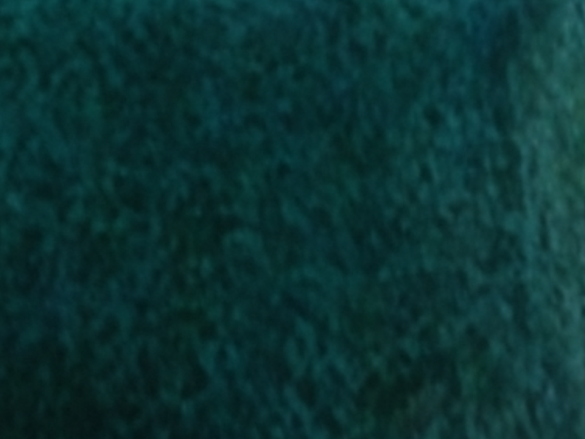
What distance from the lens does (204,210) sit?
0.291ft

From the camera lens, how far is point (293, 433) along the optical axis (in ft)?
0.289

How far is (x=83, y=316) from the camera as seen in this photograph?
89 mm

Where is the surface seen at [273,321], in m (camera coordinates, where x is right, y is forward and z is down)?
(-0.001, 0.089, 0.005)

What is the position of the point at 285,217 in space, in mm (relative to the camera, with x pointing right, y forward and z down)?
(0, 89, 0)

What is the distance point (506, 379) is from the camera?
0.292ft

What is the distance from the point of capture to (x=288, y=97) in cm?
8.9

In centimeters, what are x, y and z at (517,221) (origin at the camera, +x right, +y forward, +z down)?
(1.1, 9.0, 0.0)

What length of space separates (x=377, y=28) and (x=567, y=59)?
0.40 inches

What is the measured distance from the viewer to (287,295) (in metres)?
0.089

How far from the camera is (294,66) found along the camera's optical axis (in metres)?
0.089

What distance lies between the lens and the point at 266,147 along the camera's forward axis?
0.291 feet

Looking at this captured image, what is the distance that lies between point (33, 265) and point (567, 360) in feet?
0.089

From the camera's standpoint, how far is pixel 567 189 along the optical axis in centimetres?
9.1
